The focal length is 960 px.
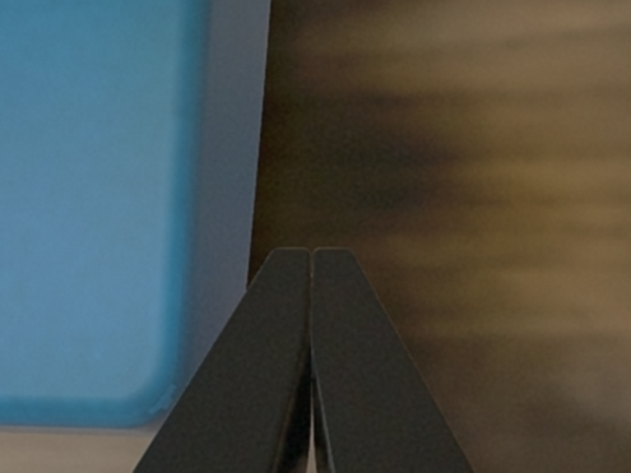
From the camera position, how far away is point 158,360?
92mm

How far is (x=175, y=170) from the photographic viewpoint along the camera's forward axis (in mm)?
93

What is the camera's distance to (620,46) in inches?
5.16

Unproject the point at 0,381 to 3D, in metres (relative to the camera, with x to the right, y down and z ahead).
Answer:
(-0.031, 0.014, 0.094)

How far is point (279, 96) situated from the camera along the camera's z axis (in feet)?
0.449

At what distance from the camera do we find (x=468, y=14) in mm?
136

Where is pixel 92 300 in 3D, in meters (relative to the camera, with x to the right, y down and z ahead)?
(-0.022, 0.006, 0.093)

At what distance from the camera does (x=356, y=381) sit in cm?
8.3

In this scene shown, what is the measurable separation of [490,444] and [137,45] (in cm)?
6.5

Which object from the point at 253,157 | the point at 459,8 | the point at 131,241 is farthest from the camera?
the point at 459,8

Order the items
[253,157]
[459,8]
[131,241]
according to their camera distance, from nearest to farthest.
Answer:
1. [131,241]
2. [253,157]
3. [459,8]

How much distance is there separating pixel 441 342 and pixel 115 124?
53 millimetres

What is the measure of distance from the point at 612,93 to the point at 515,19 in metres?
0.017

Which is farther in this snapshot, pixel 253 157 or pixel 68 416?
pixel 253 157

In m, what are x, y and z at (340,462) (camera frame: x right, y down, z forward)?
(0.002, 0.018, 0.075)

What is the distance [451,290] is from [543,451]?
2.3 cm

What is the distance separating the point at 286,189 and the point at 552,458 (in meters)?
0.050

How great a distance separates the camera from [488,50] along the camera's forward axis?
134 mm

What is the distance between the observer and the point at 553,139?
12.9 centimetres

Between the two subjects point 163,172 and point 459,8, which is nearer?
point 163,172

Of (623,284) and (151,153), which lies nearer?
(151,153)

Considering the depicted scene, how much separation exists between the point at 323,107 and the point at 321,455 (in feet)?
0.197

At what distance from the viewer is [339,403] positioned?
0.081 m
